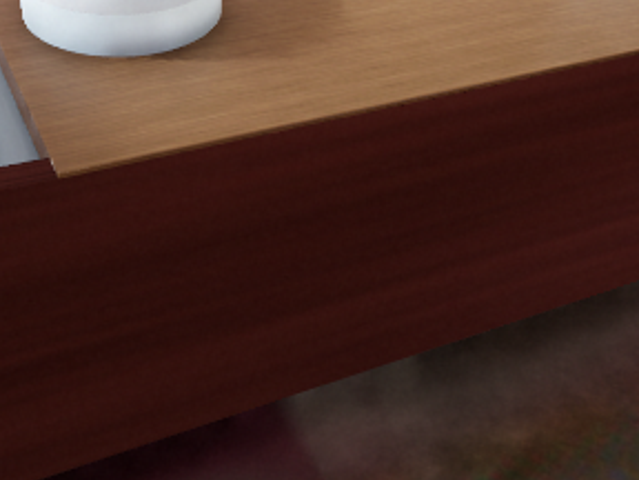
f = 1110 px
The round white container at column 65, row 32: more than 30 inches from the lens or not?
No
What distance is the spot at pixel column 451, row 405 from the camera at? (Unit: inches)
37.0 inches
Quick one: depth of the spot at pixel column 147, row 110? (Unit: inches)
21.3 inches
